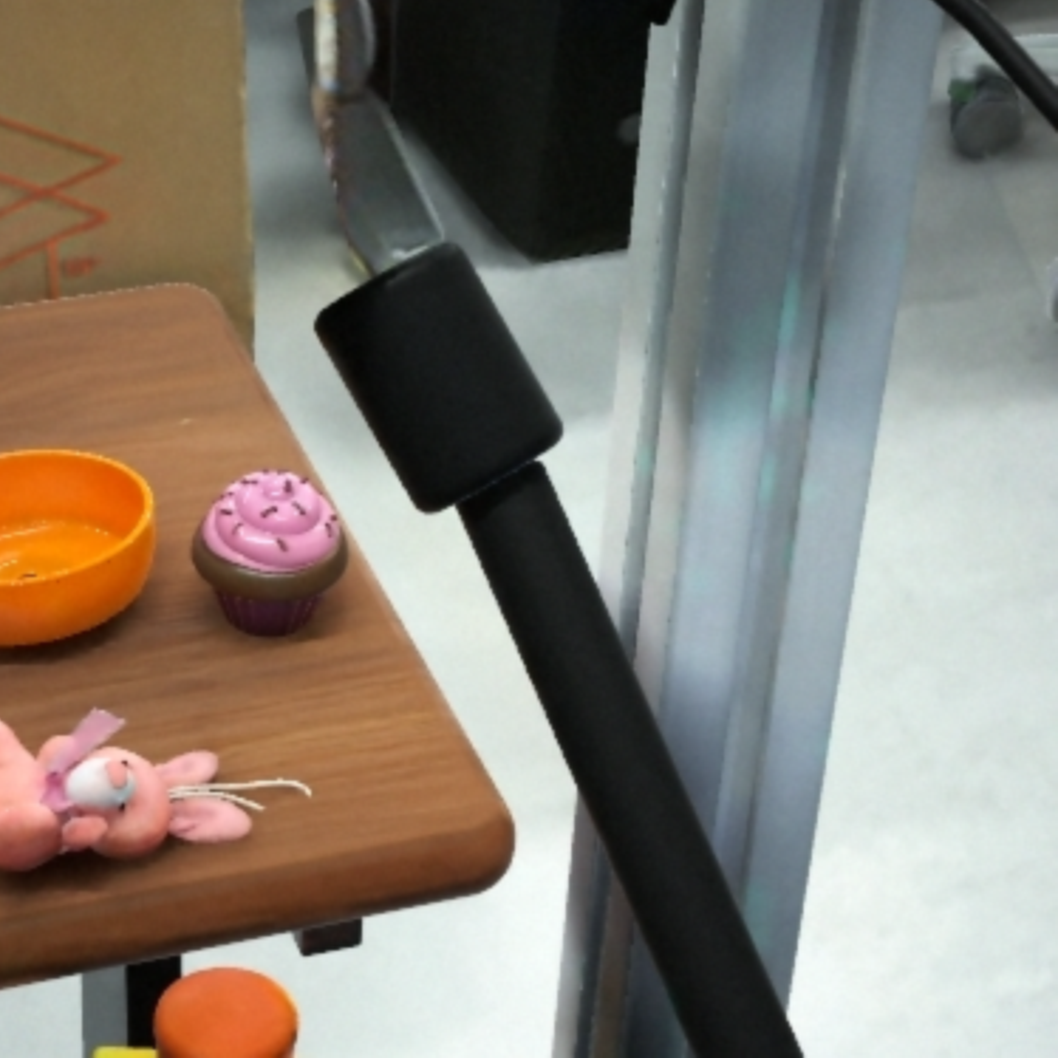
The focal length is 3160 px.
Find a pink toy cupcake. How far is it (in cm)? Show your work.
Location: (250, 536)
Edge pixels: (230, 484), (310, 616)
Apparent size = √((310 − 230)² + (616 − 484)²) = 154 px
Actual size ≈ 5.1 cm
Distance from the camera = focal length × actual size / apparent size = 3160 × 5.1 / 154 = 104.6 cm
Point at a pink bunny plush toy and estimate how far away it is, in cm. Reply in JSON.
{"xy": [131, 804], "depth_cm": 93.0}
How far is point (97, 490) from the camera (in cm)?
107.5
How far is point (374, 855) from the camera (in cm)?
95.3
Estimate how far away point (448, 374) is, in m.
0.46
